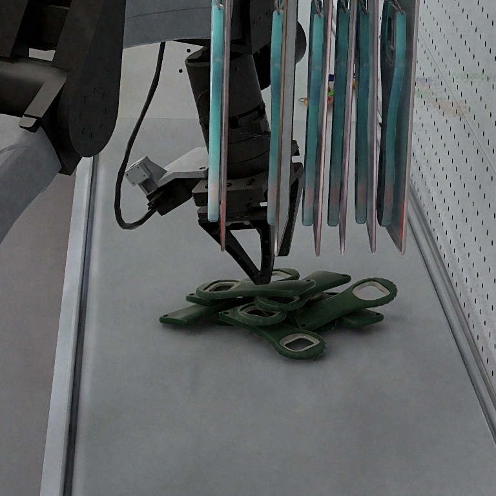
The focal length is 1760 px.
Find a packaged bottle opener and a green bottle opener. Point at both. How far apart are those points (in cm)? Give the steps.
Packaged bottle opener: pixel (218, 40), depth ≈ 100.2 cm
Green bottle opener: pixel (284, 287), depth ≈ 156.0 cm
Offset across the image ≈ 15.5 cm
Depth offset = 156.0 − 100.2 = 55.8 cm
Distance = √(offset across the image² + depth offset²) = √(15.5² + 55.8²) = 57.9 cm
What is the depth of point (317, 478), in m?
1.320
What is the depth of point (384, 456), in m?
1.358
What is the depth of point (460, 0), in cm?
167.8
